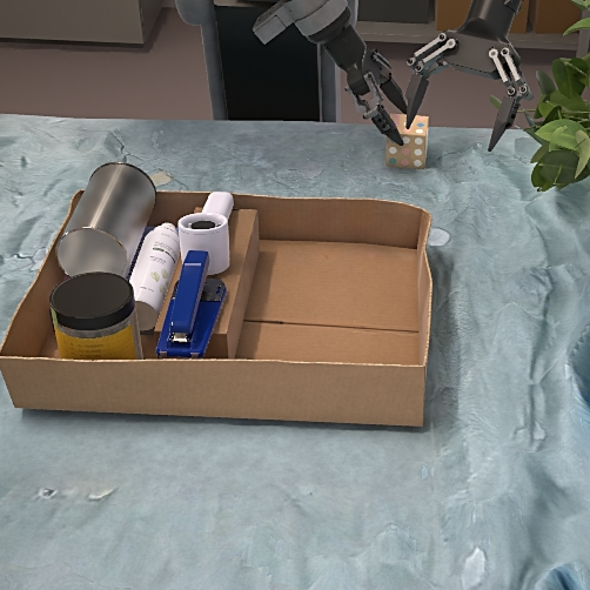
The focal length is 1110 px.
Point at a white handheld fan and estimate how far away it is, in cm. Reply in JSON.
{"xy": [201, 237], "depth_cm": 123.5}
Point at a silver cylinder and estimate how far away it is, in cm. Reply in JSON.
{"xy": [82, 247], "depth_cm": 132.8}
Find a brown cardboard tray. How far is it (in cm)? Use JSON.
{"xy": [348, 313], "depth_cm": 132.8}
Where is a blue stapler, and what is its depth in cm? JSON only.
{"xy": [195, 330], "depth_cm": 115.2}
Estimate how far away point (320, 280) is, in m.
1.38
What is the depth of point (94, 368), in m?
1.13
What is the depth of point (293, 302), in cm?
134.0
